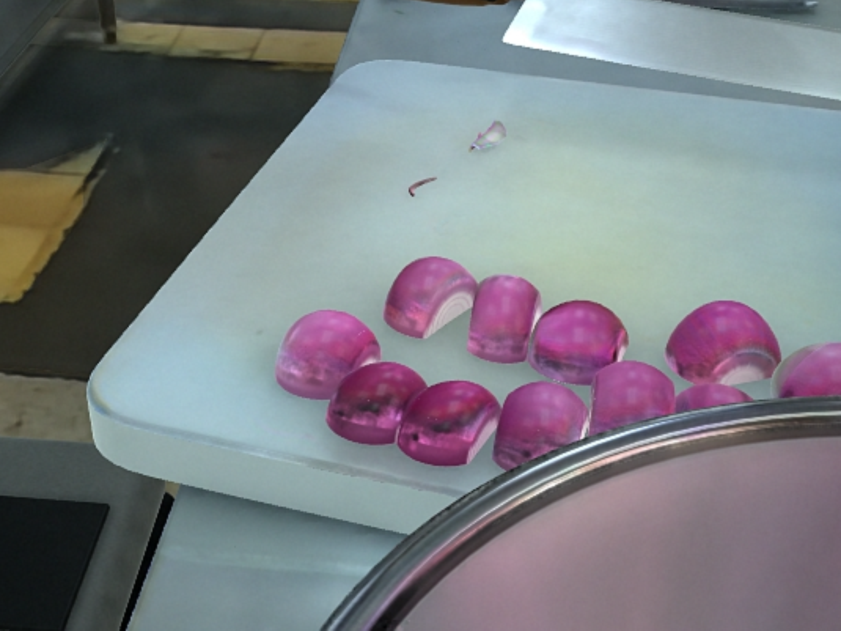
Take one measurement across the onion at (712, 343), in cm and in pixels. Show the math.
Real span ≈ 4.5 cm
Opposite edges: (668, 343), (778, 343)
Apparent span = 778 - 668 = 110 px
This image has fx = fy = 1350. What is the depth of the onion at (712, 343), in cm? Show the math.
Distance from the camera = focal length * real span / apparent span = 1350 * 4.5 / 110 = 55.2 cm
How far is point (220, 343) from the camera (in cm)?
60.8
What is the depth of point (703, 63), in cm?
72.9
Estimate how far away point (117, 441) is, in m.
0.570
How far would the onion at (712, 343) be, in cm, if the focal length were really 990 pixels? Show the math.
Distance from the camera = focal length * real span / apparent span = 990 * 4.5 / 110 = 40.5 cm
